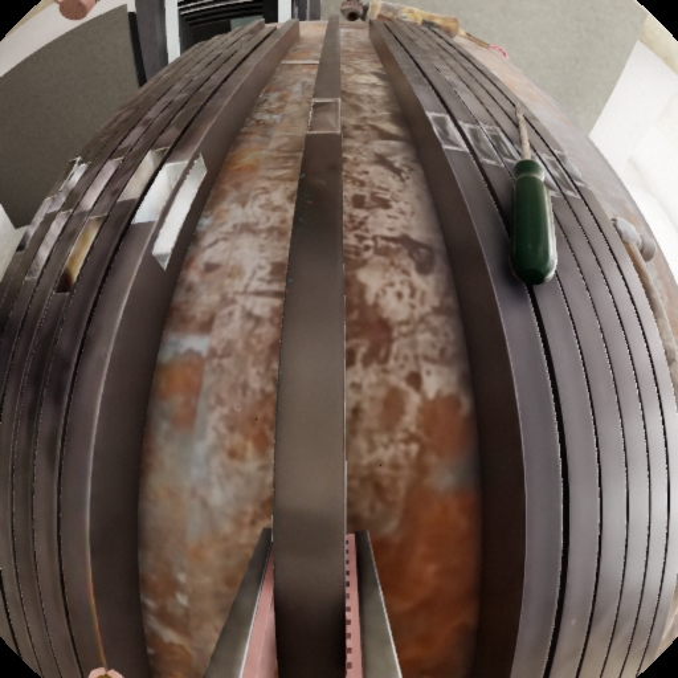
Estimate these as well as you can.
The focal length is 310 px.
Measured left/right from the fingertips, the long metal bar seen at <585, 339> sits 118 mm to the right.
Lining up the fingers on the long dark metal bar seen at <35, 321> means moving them 151 mm to the left and 73 mm up.
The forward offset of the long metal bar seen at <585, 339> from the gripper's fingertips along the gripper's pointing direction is 39 mm.
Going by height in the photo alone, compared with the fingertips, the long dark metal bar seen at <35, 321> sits higher.
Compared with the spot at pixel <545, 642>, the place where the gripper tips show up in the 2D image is higher.
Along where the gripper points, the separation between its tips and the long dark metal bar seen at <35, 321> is 39 mm.
